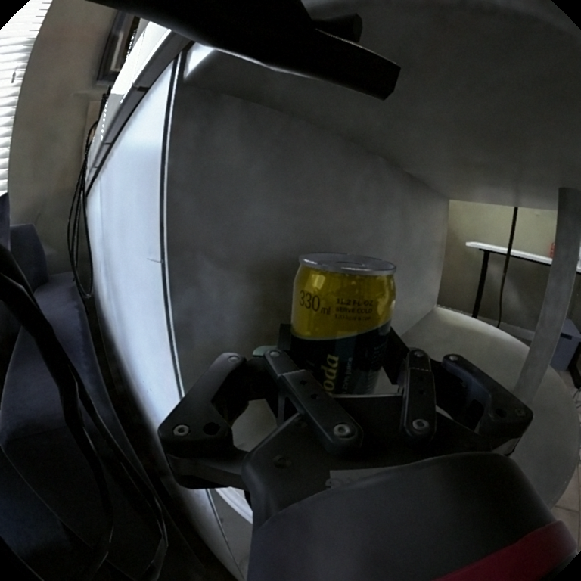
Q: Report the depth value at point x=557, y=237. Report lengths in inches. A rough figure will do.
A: 7
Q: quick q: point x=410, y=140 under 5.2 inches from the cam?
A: nope
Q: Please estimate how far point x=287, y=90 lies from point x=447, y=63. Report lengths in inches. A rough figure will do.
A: 3
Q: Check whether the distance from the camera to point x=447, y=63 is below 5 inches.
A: yep
